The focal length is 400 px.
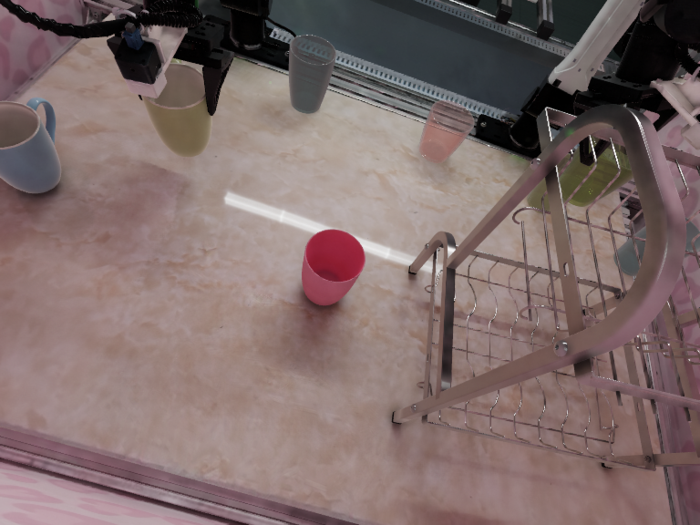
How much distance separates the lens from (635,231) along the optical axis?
0.891 m

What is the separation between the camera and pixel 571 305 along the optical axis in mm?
260

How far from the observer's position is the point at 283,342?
1.775 ft

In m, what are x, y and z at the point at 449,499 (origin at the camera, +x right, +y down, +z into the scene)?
(0.124, 0.294, 0.493)

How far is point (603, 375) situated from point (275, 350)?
20.19 inches

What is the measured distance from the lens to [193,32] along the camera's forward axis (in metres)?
0.449

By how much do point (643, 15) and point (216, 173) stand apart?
58.0cm

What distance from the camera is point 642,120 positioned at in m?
0.228

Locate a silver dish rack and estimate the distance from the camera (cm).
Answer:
(640,151), 21.9 cm

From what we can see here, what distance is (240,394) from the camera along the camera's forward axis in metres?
0.498

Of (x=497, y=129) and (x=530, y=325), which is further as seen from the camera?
(x=497, y=129)

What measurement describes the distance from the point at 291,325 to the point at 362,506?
0.780 feet

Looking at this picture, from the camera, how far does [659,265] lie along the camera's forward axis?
191 mm

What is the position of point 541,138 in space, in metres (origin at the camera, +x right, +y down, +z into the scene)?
(0.169, -0.109, 0.350)

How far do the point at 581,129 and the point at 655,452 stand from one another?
560 mm

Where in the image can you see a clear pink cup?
(446, 132)

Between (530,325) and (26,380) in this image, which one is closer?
(26,380)

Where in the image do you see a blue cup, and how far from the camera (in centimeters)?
(35, 148), 50.0 centimeters

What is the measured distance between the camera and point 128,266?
0.544 metres

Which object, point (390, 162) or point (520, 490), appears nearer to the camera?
point (520, 490)
